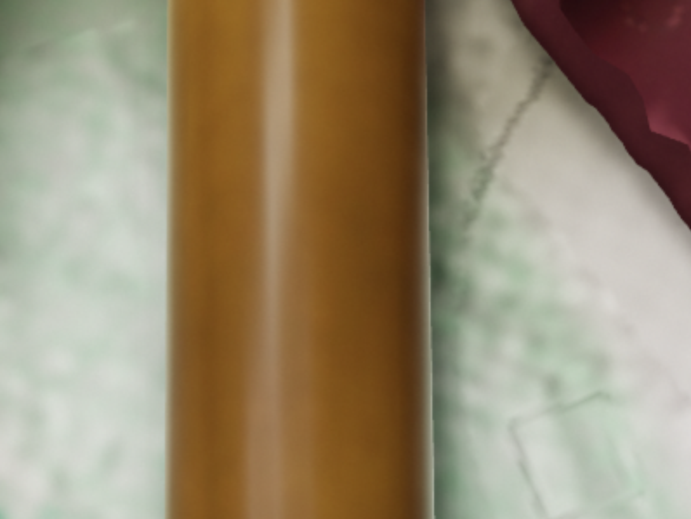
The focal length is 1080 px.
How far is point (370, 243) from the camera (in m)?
0.10
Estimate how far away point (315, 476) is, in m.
0.09
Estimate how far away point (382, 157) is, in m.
0.10
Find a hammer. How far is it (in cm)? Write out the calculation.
Pixel: (261, 427)
Edges: (164, 406), (431, 406)
Size in the image = 431 - 164 = 267 px
Actual size ≈ 2.5 cm
Distance = focal length * actual size / size in the image = 1080 * 2.5 / 267 = 10.1 cm
